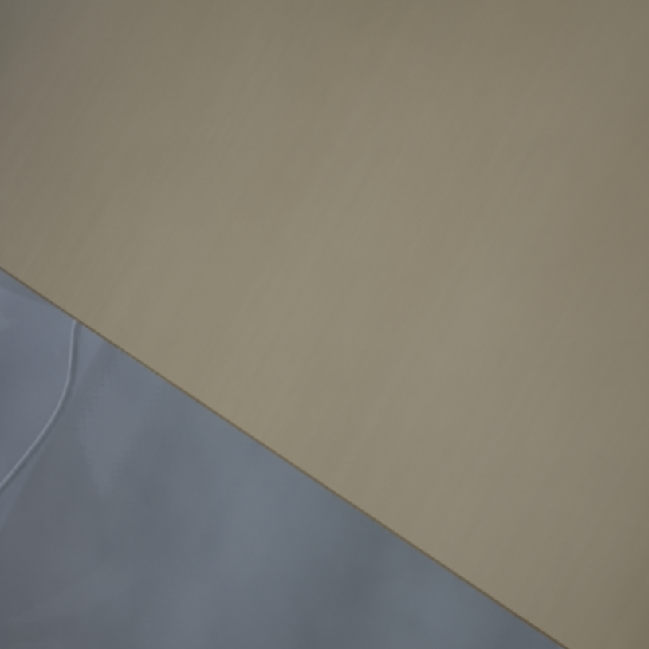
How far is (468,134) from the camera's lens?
26.5 centimetres

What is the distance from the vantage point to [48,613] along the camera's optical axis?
119.8 centimetres

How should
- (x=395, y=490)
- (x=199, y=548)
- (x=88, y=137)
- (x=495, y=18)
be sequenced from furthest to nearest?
1. (x=199, y=548)
2. (x=88, y=137)
3. (x=495, y=18)
4. (x=395, y=490)

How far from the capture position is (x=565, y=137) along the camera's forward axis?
253mm

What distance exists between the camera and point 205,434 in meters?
1.16

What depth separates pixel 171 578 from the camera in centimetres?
113.6

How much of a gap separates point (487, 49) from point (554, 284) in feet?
0.23

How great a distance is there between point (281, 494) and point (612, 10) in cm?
89.5

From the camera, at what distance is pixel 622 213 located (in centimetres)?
24.1

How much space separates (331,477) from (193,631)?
0.91 m

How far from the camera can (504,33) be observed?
26.8 cm

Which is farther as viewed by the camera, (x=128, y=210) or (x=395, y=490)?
(x=128, y=210)

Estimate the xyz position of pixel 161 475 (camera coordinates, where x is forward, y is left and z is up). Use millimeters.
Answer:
(1175, 193, -179)

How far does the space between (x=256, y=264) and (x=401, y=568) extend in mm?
788

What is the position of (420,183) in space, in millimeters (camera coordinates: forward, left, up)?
(268, -26, 39)

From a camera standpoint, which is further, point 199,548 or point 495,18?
point 199,548

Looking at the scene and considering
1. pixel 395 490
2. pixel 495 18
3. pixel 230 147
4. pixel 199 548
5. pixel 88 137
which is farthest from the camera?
pixel 199 548

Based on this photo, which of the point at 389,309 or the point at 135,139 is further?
the point at 135,139

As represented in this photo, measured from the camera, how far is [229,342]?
283mm

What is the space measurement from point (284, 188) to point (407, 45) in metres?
0.05

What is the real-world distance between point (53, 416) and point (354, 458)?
3.479 feet

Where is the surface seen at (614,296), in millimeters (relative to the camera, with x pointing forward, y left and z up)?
(237, -71, 7)

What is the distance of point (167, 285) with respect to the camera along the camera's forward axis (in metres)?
0.30
